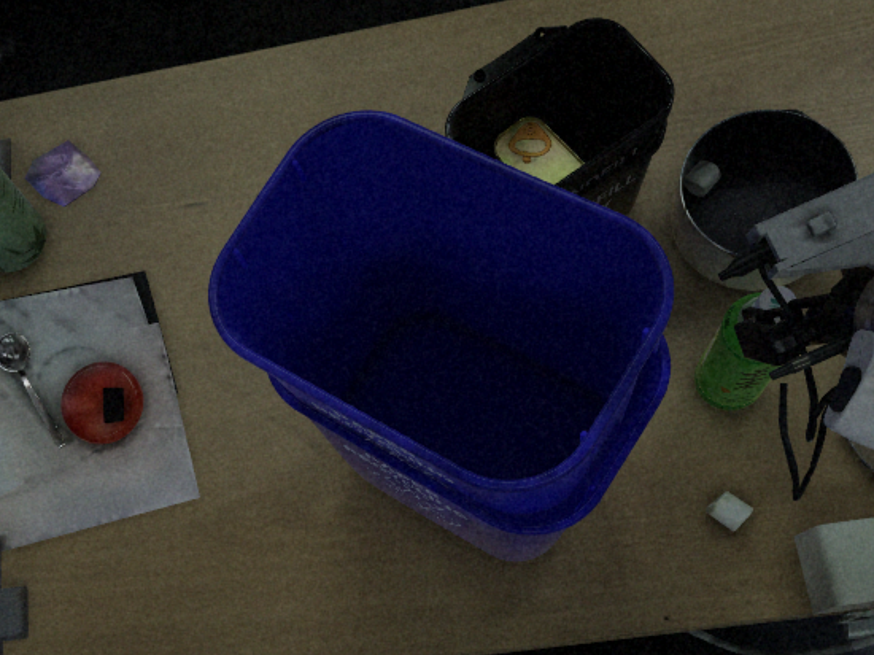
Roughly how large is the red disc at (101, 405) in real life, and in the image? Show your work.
True size ≈ 9.3 cm
Edges: (101, 360), (101, 443)
Size in the image = 443 - 360 = 83 px
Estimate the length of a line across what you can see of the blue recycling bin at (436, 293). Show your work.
True size ≈ 29.5 cm
Edges: (262, 189), (627, 405)
Size in the image = √((627 - 262)² + (405 - 189)²) = 424 px
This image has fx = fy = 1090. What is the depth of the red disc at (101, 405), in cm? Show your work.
Distance = focal length · true size / size in the image = 1090 · 9.3 / 83 = 122.1 cm
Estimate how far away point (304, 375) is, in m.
0.928
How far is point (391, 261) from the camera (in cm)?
94.5
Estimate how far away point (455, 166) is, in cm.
75.8
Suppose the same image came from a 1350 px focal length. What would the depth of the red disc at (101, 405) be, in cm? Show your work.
Distance = focal length · true size / size in the image = 1350 · 9.3 / 83 = 151.3 cm
